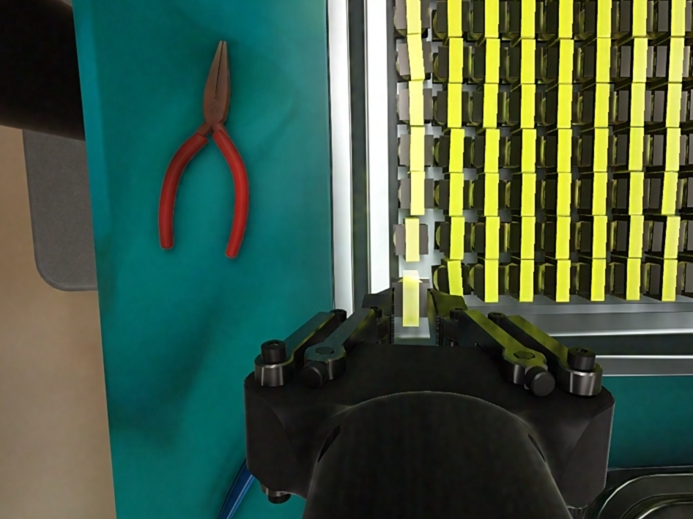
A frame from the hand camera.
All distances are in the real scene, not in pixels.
(1) Next, the distance between the point at <341, 274> and the point at <672, 6>.
Solution: Around 23.7 cm.
(2) Distance between the point at <422, 379> and the red handled long nose pliers at pixel <212, 92> please
Solution: Around 21.8 cm.
(3) Report the point-to-point distance between the point at <469, 417> and the point at <382, 40>.
Solution: Around 24.4 cm.
(4) Is the red handled long nose pliers at pixel <212, 92> less than 34 cm away from where the picture was taken? Answer yes or no.
Solution: Yes.
(5) Tell me whether the point at <38, 252> is closer to the camera than the point at <469, 417>. Answer yes or no.
Solution: No.
(6) What's the camera's distance to the point at <672, 6>?
Solution: Around 23.6 cm.
(7) How far does the camera sit from the point at <411, 64>?
Solution: Around 24.3 cm.
